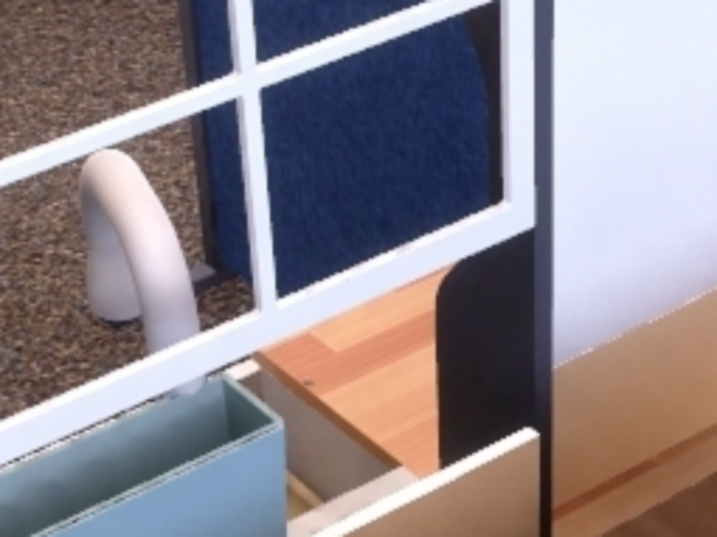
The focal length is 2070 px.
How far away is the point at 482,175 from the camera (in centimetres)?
179.7

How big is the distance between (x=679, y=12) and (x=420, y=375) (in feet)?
1.044

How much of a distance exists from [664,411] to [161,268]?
35.2 cm

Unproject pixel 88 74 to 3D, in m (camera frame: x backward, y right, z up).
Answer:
(-2.768, -0.363, 0.261)

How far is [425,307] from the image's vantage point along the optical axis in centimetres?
131.4

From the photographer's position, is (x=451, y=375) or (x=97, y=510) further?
(x=451, y=375)

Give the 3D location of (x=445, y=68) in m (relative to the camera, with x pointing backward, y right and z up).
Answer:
(-1.783, 0.075, 0.172)

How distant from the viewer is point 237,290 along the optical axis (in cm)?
230.6

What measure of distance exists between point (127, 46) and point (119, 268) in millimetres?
1815

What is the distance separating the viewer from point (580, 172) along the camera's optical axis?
1.036 meters

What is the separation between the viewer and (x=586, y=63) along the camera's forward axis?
1.005 metres

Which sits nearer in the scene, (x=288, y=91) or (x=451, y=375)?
(x=451, y=375)

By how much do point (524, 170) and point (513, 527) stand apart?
8.12 inches

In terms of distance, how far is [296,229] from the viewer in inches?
83.41

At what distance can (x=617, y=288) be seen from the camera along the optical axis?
3.583ft

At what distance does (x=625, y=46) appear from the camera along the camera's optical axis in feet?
3.336

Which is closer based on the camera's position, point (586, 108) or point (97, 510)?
point (97, 510)
